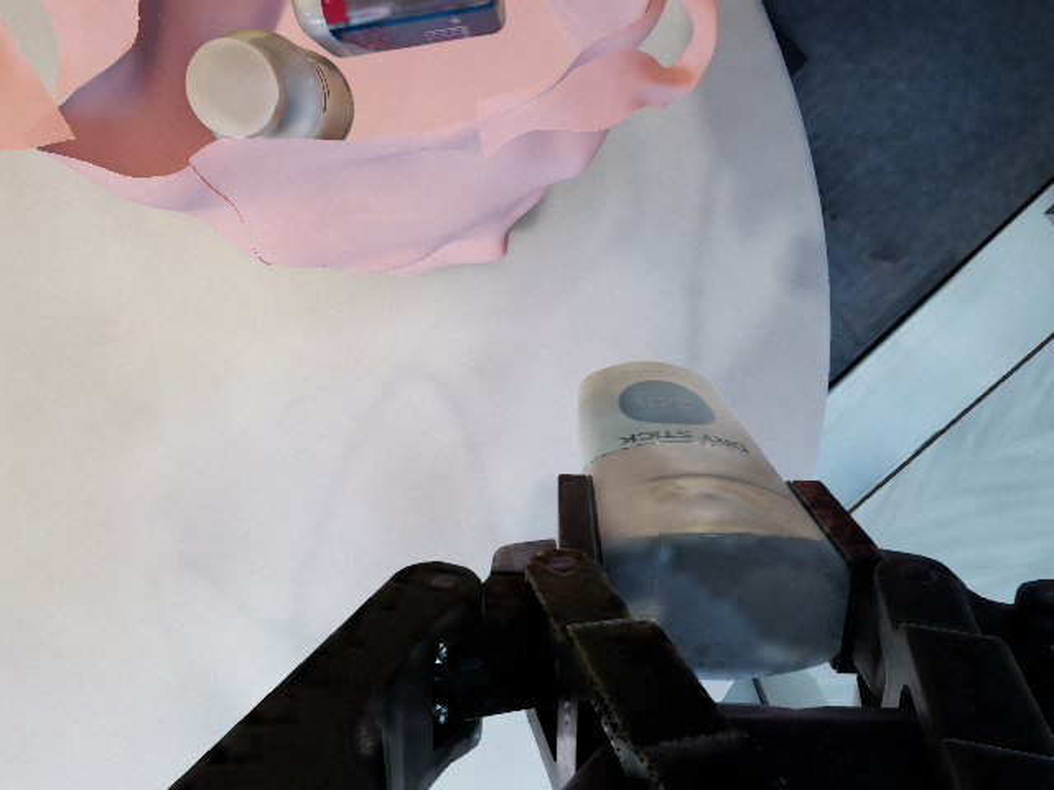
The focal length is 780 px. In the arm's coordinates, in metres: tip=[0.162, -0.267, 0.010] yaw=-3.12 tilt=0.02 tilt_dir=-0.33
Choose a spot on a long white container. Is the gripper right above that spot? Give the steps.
Long white container: pixel (641, 412)
Going straight down, the gripper lands at: (644, 409)
Offset right in the image ≈ -0.007 m
Offset up in the image ≈ 0.014 m
Image right, in the arm's axes = (cos(yaw), sin(yaw)) = (cos(-3.12), sin(-3.12)) = (-1.000, -0.022)
Image up, in the arm's axes = (-sin(yaw), cos(yaw)) = (0.022, -1.000)
Move = offset right × image right + offset up × image up = -0.007 × (-1.000, -0.022) + 0.014 × (0.022, -1.000) = (0.007, -0.014) m
Target = tip + move = (0.162, -0.267) + (0.007, -0.014) = (0.169, -0.281) m
Distance to move = √(0.007² + (-0.014)²) = 0.016 m
Lined up (within 0.02 m)? 0.016 < 0.02, so yes
